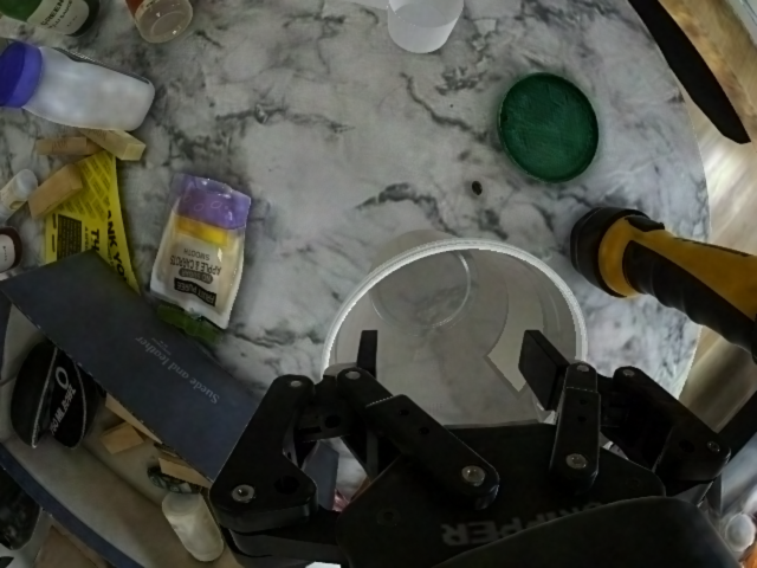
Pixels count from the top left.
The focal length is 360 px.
Q1. How far left or right of the fingertips is the white bottle at (104, 86)?
A1. 20.9 centimetres to the left, more or less.

Q2. Project the fingertip-to-wooden block at (60, 189) vector onto the approach axis: how long is it?
A2. Roughly 8.9 centimetres ahead of the tips.

Q3. How far is the white bottle at (104, 86) from me, looking through this camera?
A3. That's 16.2 centimetres.

Q4. Operator question: how far should I jog the arm left/right and up/down to center on the small packet at (206, 246)?
A4. Approximately 15.7 centimetres to the left and 3.3 centimetres up.

Q5. Relative to the gripper's current aim, how far over and up or down is the wooden block at (60, 189)?
A5. 32.1 centimetres to the left and 9.1 centimetres up, roughly.

Q6. Is the green lid positioned less than 10 centimetres from the arm's fingertips? Yes or no?
A6. No.

Q7. How big a vertical shift, in the end effector's frame, aims the gripper at the white bottle at (104, 86)?
A7. That's 15.0 centimetres up, gripper frame.

